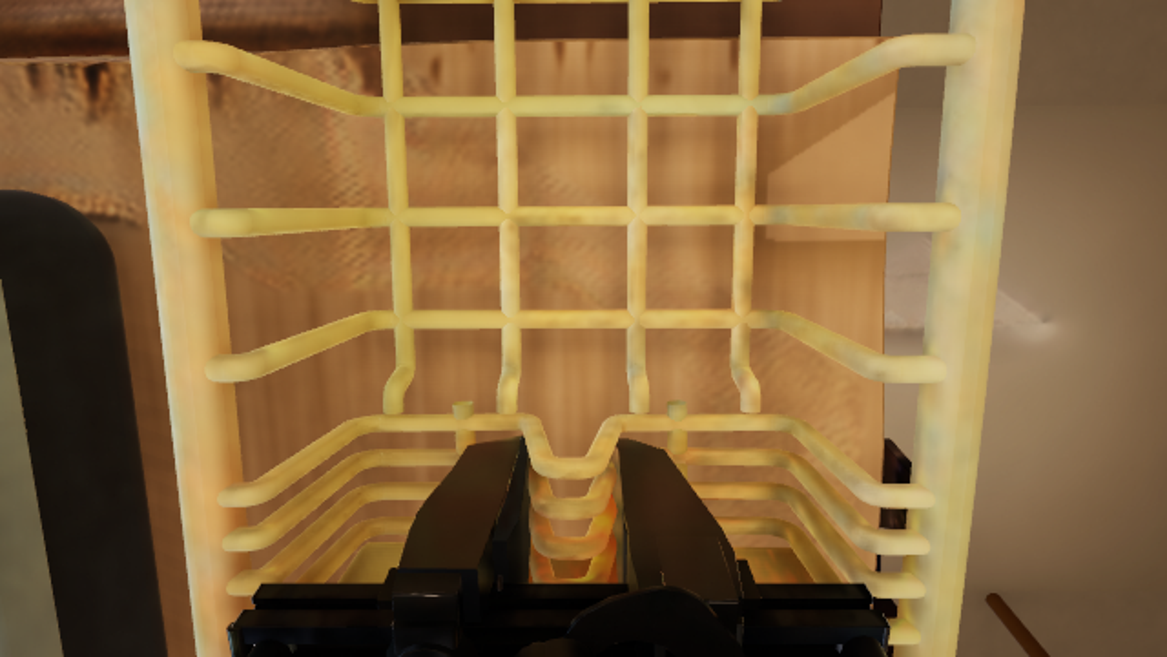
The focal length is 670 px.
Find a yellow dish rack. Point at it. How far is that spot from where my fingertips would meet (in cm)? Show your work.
Where the fingertips would meet: at (571, 485), depth ≈ 14.8 cm
Yellow dish rack: at (954, 393), depth ≈ 10.7 cm
Ahead = object depth − fingertip depth = 10.7 − 14.8 = -4.1 cm
Right of the fingertips ≈ 6.1 cm
Down from the fingertips ≈ -2.4 cm
Straight-line distance = √(ahead² + right² + down²) = √((-4.1)² + 6.1² + (-2.4)²) = 7.7 cm
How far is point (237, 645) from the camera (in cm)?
10.2
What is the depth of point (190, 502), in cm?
11.0
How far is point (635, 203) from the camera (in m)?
0.153
